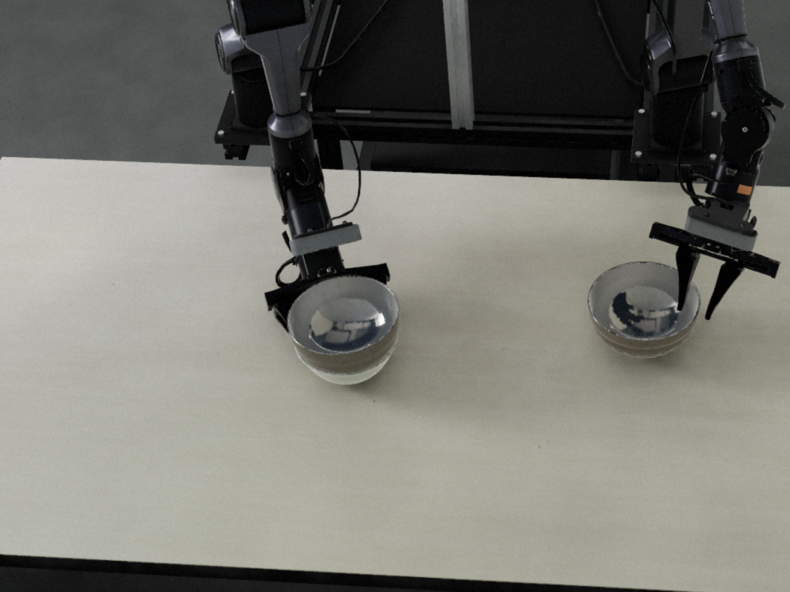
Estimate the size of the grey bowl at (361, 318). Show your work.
True size ≈ 14.3 cm
Opposite edges: (286, 324), (399, 324)
Apparent size = 399 − 286 = 113 px
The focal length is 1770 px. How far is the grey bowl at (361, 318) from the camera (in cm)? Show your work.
Depth = focal length × true size / apparent size = 1770 × 14.3 / 113 = 224.0 cm
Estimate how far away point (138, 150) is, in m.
3.77
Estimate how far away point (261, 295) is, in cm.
236.7
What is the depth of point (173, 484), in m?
2.14
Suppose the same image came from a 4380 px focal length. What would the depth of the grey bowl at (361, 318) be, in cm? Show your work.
Depth = focal length × true size / apparent size = 4380 × 14.3 / 113 = 554.3 cm
